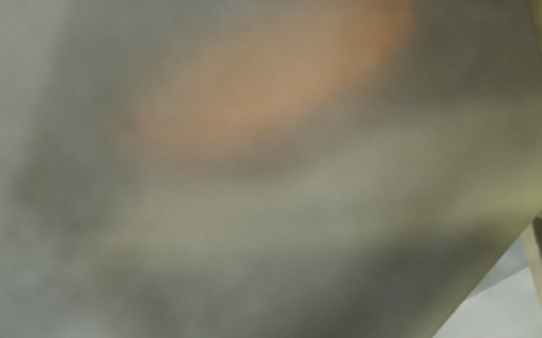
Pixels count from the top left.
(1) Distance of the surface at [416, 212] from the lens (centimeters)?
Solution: 22.5
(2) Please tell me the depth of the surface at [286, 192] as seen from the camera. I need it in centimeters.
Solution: 18.6
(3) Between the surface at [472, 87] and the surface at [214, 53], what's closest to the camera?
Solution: surface at [214, 53]
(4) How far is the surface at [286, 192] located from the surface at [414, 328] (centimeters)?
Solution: 7.7
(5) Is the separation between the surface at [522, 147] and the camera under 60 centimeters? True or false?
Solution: True.
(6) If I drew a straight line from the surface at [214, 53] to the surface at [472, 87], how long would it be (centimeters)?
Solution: 10.3
